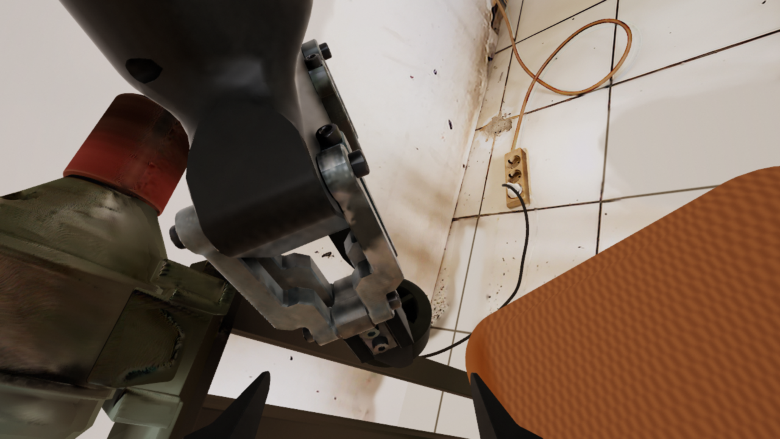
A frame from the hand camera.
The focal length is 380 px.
how much do i slide the jaws over and up or down so they're lined up on point (178, 374)
(in inches) Answer in a sentence.
Move 6.3 inches left and 4.6 inches down to align with point (178, 374).

my fingertips and point (641, 358), less than 20 inches apart? Yes or no?
yes

I want to know the distance between the gripper fingertips and point (254, 338). (in inches) Answer in a sentence.
The gap is 13.5 inches.

